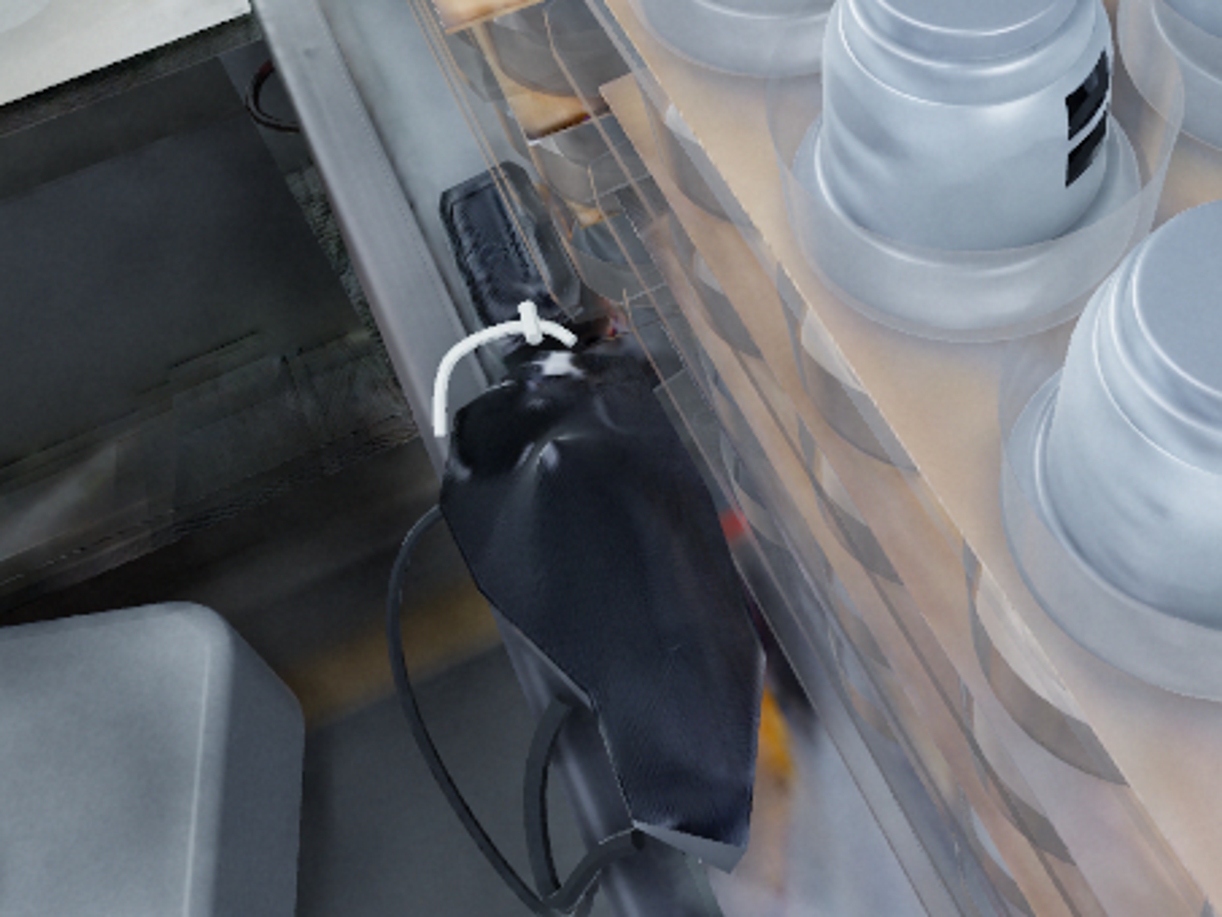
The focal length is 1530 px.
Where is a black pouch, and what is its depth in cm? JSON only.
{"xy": [643, 608], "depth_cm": 63.4}
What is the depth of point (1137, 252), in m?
0.298
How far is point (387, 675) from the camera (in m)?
1.541
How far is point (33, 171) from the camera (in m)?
1.990
